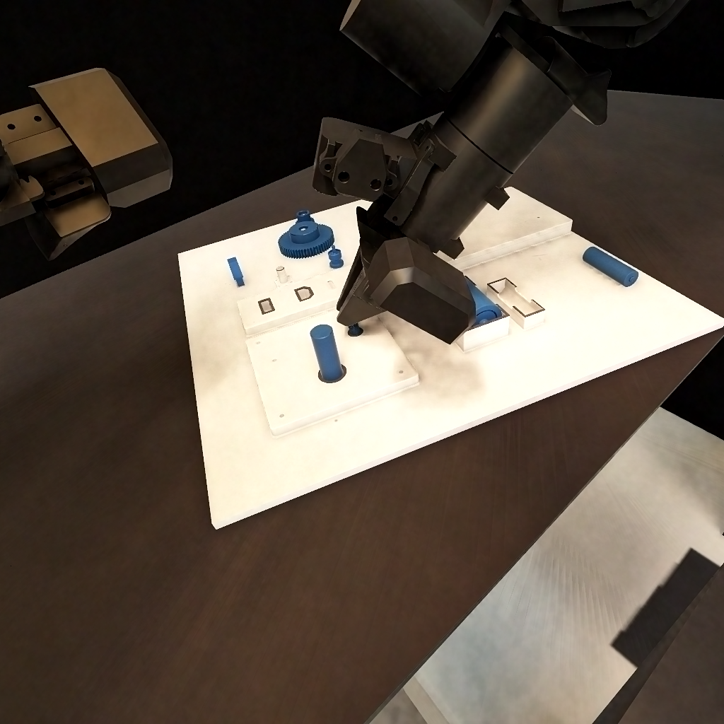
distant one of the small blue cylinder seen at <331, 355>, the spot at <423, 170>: the small blue cylinder seen at <331, 355>
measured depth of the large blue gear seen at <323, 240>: 19.9 inches
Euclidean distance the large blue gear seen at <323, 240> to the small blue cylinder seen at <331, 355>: 8.7 inches
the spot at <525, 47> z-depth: 9.5 inches
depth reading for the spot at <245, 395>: 14.0 inches
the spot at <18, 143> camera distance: 8.3 inches
